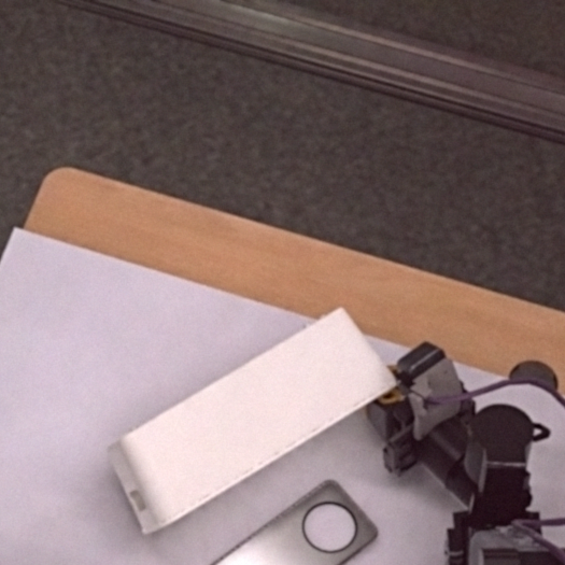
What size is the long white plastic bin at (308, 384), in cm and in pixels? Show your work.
True span ≈ 27.2 cm
Edge pixels: (125, 491), (370, 344)
Span in the image = √((370 - 125)² + (491 - 344)²) = 286 px
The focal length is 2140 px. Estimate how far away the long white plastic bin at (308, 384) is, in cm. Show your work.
Distance = focal length · true span / span in the image = 2140 · 27.2 / 286 = 203.5 cm
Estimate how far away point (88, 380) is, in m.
2.161
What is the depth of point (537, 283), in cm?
285.3
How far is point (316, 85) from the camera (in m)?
2.996
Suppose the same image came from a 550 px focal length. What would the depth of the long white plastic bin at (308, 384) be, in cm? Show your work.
Distance = focal length · true span / span in the image = 550 · 27.2 / 286 = 52.3 cm
